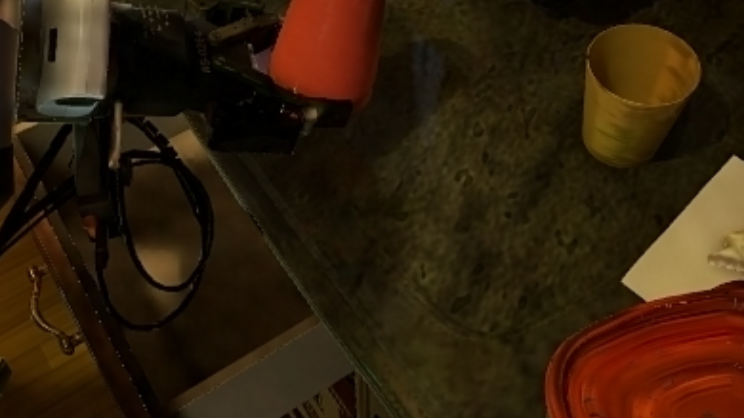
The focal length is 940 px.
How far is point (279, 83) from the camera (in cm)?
65.1
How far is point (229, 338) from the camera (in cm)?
81.3
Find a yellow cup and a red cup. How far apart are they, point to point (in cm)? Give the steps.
Yellow cup: at (624, 104), depth ≈ 63.0 cm
Red cup: at (325, 42), depth ≈ 61.5 cm
Difference in the image plane ≈ 20.5 cm
Depth difference = 63.0 − 61.5 = 1.5 cm
Straight-line distance = √(difference in the image plane² + depth difference²) = √(20.5² + 1.5²) = 20.6 cm
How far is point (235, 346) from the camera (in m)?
0.81
